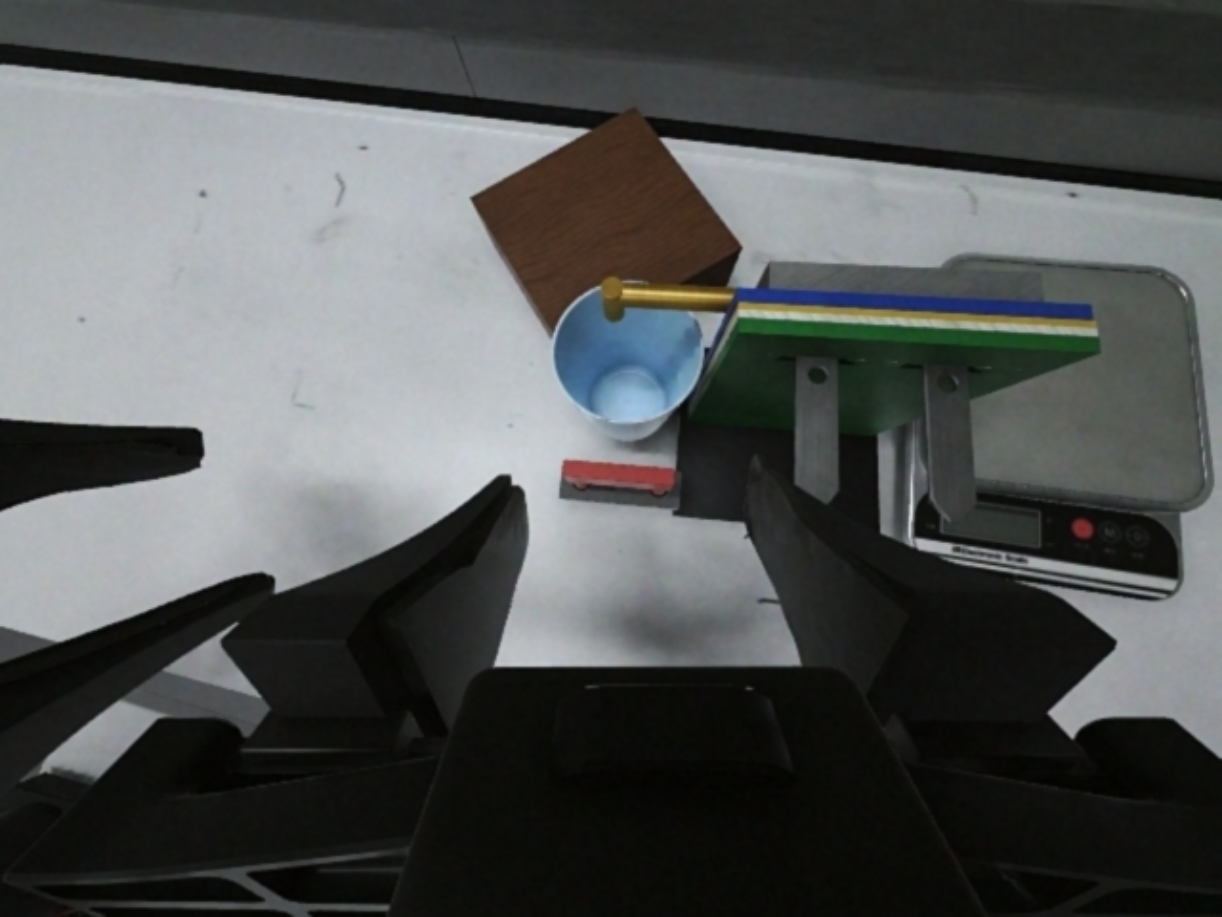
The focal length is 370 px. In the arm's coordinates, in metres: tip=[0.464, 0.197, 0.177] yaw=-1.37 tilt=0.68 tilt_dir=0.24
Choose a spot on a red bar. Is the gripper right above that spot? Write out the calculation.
Red bar: pixel (602, 470)
Going straight down, the gripper lands at: (632, 508)
Gap right in the picture: about -0.015 m
Gap up in the picture: about 0.017 m
Picture right, in the arm's axes = (cos(yaw), sin(yaw)) = (cos(-1.37), sin(-1.37)) = (0.199, -0.980)
Picture up, in the arm's axes = (-sin(yaw), cos(yaw)) = (0.980, 0.199)
Move = gap right * picture right + gap up * picture up = -0.015 * (0.199, -0.980) + 0.017 * (0.980, 0.199) = (0.014, 0.018) m
Goal = tip + move = (0.464, 0.197) + (0.014, 0.018) = (0.478, 0.215) m
Length of the move = sqrt(0.014^2 + 0.018^2) = 0.023 m
Lined up (within 0.02 m)? 0.023 >= 0.02, so no
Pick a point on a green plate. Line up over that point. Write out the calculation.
Green plate: pixel (743, 390)
Going straight down, the gripper lands at: (632, 508)
Gap right in the picture: about 0.057 m
Gap up in the picture: about 0.056 m
Picture right, in the arm's axes = (cos(yaw), sin(yaw)) = (cos(-1.37), sin(-1.37)) = (0.199, -0.980)
Picture up, in the arm's axes = (-sin(yaw), cos(yaw)) = (0.980, 0.199)
Move = gap right * picture right + gap up * picture up = 0.057 * (0.199, -0.980) + 0.056 * (0.980, 0.199) = (0.066, -0.045) m
Goal = tip + move = (0.464, 0.197) + (0.066, -0.045) = (0.530, 0.152) m
Length of the move = sqrt(0.066^2 + (-0.045)^2) = 0.080 m
Lined up before moving (within 0.02 m)? 0.080 >= 0.02, so no
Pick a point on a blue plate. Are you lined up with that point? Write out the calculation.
Blue plate: pixel (1072, 312)
Going straight down, the gripper lands at: (632, 508)
Gap right in the picture: about 0.152 m
Gap up in the picture: about 0.060 m
Picture right, in the arm's axes = (cos(yaw), sin(yaw)) = (cos(-1.37), sin(-1.37)) = (0.199, -0.980)
Picture up, in the arm's axes = (-sin(yaw), cos(yaw)) = (0.980, 0.199)
Move = gap right * picture right + gap up * picture up = 0.152 * (0.199, -0.980) + 0.060 * (0.980, 0.199) = (0.089, -0.137) m
Goal = tip + move = (0.464, 0.197) + (0.089, -0.137) = (0.553, 0.060) m
Length of the move = sqrt(0.089^2 + (-0.137)^2) = 0.163 m
Lined up (within 0.02 m)? 0.163 >= 0.02, so no
